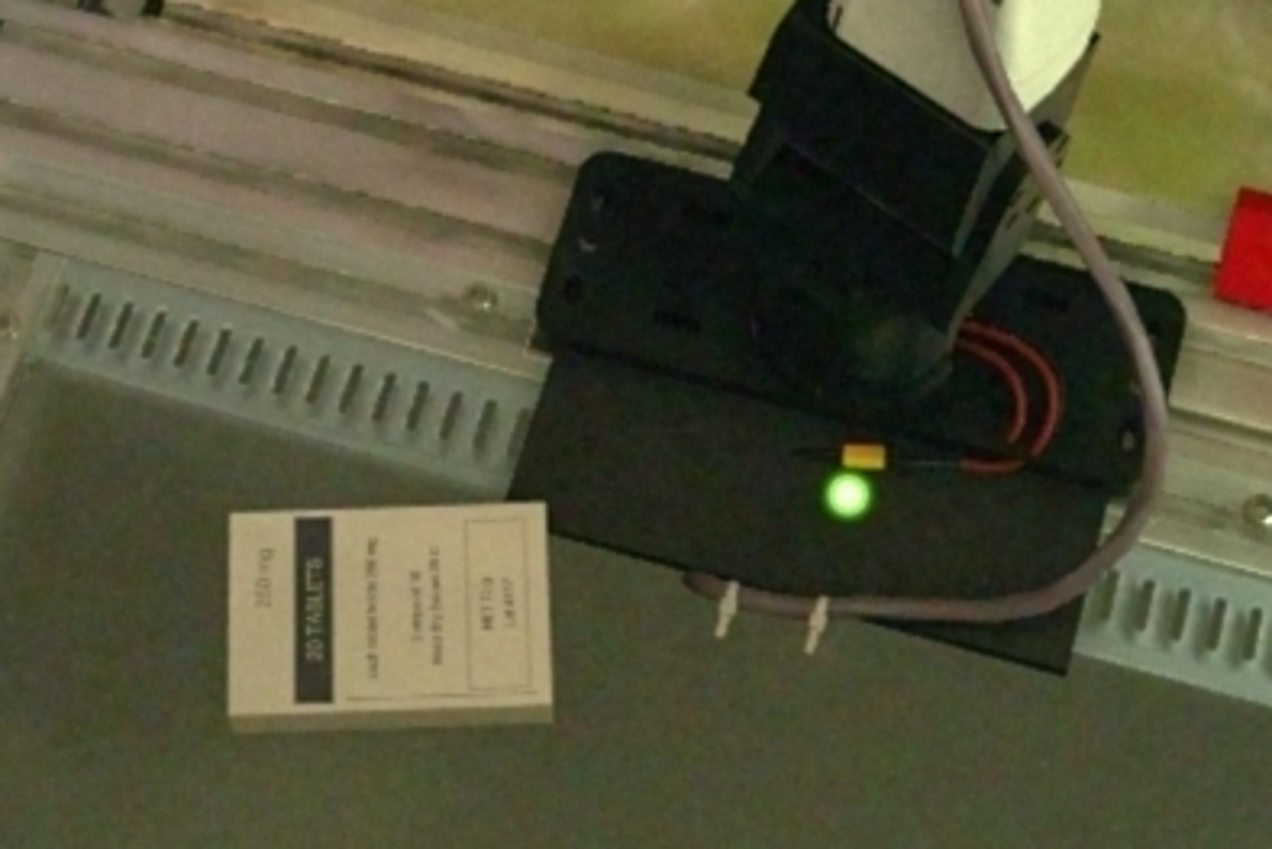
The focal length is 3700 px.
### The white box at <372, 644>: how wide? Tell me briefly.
The white box at <372, 644>: about 6.8 cm.

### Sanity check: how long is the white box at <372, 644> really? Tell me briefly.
Estimated 9.7 cm.

